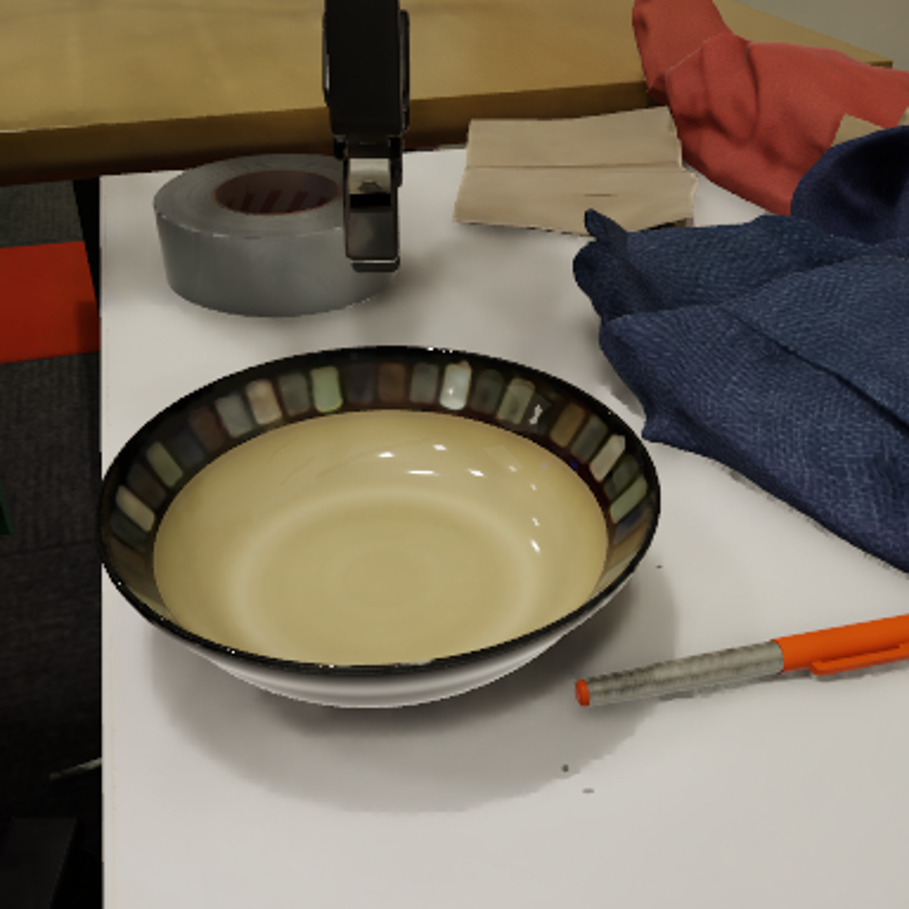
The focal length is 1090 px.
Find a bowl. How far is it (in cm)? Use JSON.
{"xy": [353, 500], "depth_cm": 46.2}
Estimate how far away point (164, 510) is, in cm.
41.2
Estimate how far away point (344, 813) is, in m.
0.344
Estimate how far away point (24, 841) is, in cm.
104.6
